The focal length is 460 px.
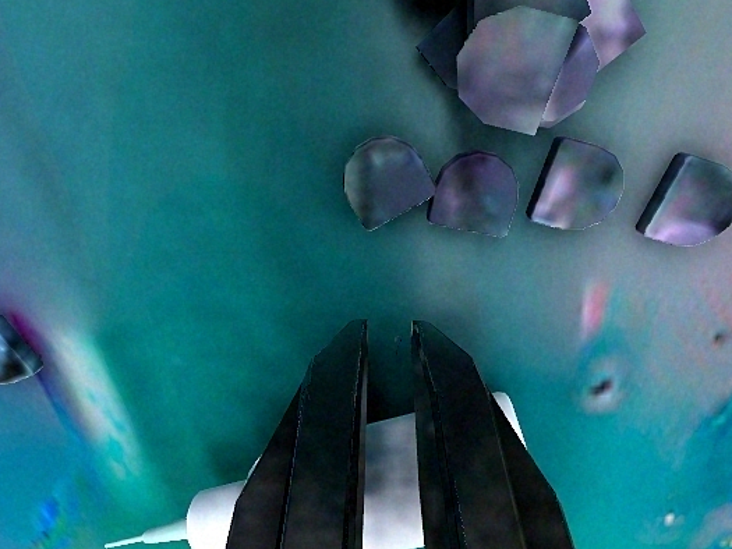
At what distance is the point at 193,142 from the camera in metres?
0.105

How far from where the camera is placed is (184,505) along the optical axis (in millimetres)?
153

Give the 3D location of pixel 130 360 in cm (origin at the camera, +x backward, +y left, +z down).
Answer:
(-13.0, 6.7, 2.4)

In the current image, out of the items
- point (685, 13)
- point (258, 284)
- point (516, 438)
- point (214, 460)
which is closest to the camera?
point (516, 438)

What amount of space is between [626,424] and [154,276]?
0.448 ft

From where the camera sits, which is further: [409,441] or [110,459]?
[110,459]

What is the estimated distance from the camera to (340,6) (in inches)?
3.65

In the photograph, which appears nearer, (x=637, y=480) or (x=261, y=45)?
(x=261, y=45)

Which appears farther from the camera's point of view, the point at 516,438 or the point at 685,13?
the point at 685,13

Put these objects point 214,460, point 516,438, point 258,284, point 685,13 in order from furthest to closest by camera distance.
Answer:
point 214,460, point 258,284, point 685,13, point 516,438

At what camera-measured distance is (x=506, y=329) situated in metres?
0.119

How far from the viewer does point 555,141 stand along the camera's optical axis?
9.7 cm

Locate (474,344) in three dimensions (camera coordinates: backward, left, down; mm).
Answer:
(-121, -29, 19)

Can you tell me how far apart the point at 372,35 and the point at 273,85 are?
23 millimetres

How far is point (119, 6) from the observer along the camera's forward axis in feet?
0.313

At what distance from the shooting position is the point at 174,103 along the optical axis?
0.102m

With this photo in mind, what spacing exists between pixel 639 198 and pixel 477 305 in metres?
0.044

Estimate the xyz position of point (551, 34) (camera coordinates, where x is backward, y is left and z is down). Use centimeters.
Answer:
(-7.6, -3.0, -3.9)

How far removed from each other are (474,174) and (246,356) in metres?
0.077

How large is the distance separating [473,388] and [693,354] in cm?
8.8

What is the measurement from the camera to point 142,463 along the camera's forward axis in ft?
0.479

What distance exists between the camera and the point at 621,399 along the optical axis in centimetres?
12.5

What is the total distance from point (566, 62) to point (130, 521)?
18.7cm
